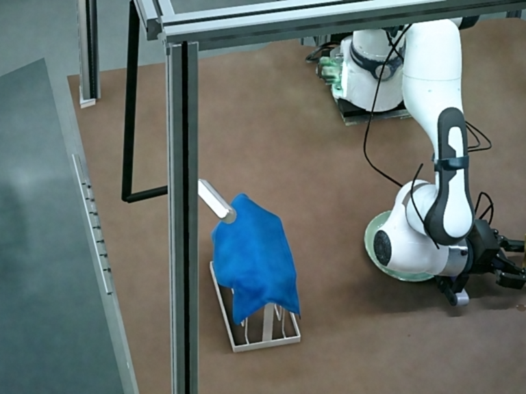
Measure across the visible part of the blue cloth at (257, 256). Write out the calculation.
Physical span ≈ 15.8 cm
Edge pixels: (213, 261), (291, 254)
Apparent span = √((291 − 213)² + (261 − 254)²) = 78 px
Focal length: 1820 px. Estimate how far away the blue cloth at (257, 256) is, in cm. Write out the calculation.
Depth = focal length × physical span / apparent span = 1820 × 15.8 / 78 = 368.7 cm
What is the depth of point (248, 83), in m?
4.075
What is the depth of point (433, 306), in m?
3.652
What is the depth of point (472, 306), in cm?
365.4
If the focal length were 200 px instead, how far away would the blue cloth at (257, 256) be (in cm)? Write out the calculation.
Depth = focal length × physical span / apparent span = 200 × 15.8 / 78 = 40.5 cm
